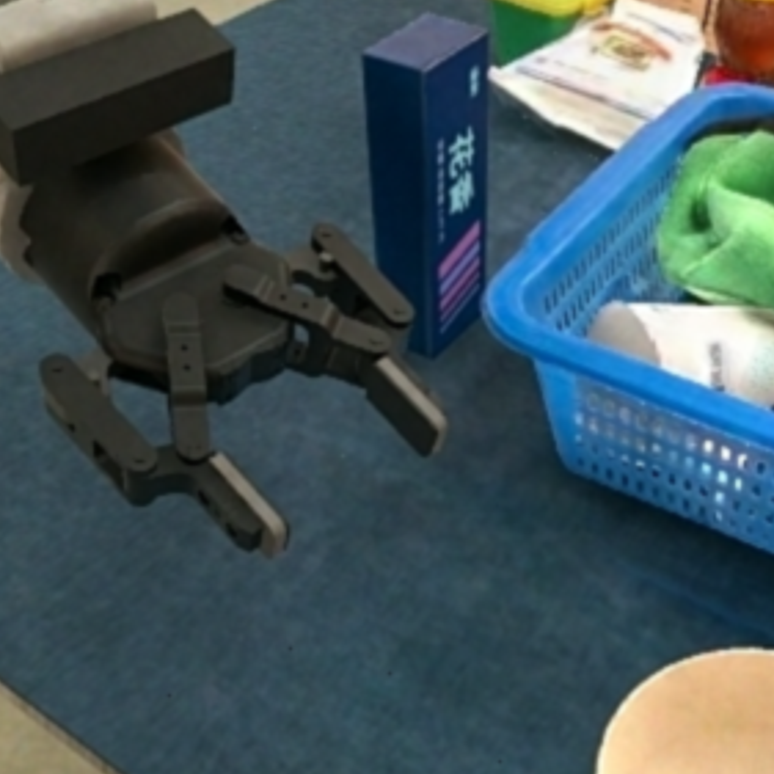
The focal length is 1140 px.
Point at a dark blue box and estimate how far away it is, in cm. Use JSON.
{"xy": [428, 252], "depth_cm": 57.1}
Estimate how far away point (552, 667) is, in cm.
47.4
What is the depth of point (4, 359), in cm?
62.1
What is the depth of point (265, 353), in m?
0.434
